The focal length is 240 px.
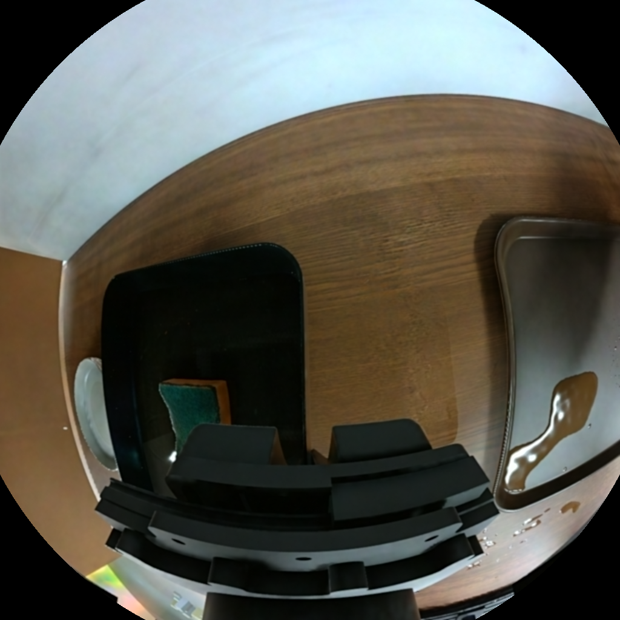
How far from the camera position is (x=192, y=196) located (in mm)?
266

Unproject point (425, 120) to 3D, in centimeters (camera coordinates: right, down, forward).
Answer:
(13.4, -21.9, 19.7)

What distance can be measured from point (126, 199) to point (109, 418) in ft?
1.156

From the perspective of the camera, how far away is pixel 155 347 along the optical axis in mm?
178

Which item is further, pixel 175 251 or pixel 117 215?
pixel 117 215

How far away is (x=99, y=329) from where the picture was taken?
0.997ft

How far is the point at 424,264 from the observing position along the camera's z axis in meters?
0.190

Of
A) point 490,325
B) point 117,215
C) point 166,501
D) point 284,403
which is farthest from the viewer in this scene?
point 117,215

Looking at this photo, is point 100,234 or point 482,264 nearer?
point 482,264

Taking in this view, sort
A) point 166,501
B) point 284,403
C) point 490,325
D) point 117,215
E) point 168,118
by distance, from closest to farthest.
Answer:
point 166,501
point 284,403
point 490,325
point 168,118
point 117,215

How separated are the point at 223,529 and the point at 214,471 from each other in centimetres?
1.2

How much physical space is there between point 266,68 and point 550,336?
0.391 metres

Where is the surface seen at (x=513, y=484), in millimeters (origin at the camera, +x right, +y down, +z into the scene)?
(208, 179, 136)

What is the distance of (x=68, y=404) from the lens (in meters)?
0.346

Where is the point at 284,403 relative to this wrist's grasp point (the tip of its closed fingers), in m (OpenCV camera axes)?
(-0.015, -0.034, 0.009)

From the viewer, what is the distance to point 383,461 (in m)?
0.036

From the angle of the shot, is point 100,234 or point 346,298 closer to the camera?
point 346,298

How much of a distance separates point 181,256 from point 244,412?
204mm

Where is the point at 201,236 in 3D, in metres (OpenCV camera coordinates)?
(-0.125, -0.085, 0.253)

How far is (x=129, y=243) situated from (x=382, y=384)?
39.6cm

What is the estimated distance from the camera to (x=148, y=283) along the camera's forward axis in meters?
0.172

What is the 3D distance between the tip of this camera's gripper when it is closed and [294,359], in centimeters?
6.5

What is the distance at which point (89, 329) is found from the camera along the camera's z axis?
1.039 ft

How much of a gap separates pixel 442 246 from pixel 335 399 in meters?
0.164

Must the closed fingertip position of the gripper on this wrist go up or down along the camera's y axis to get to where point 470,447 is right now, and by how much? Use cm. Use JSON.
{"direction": "down", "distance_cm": 3.0}

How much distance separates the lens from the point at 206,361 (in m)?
0.165

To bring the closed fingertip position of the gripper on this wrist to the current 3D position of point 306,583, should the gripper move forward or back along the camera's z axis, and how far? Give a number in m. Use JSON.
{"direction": "back", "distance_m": 0.118}
